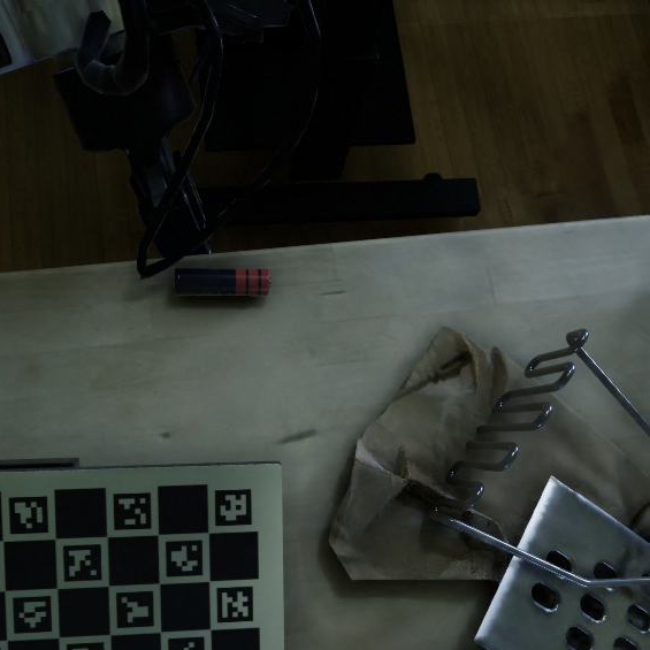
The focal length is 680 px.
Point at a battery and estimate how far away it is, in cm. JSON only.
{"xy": [208, 285], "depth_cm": 35.3}
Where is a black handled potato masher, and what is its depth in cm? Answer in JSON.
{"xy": [625, 404], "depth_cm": 33.0}
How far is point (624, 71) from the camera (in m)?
1.560
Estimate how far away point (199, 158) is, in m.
1.412
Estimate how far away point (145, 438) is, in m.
0.344
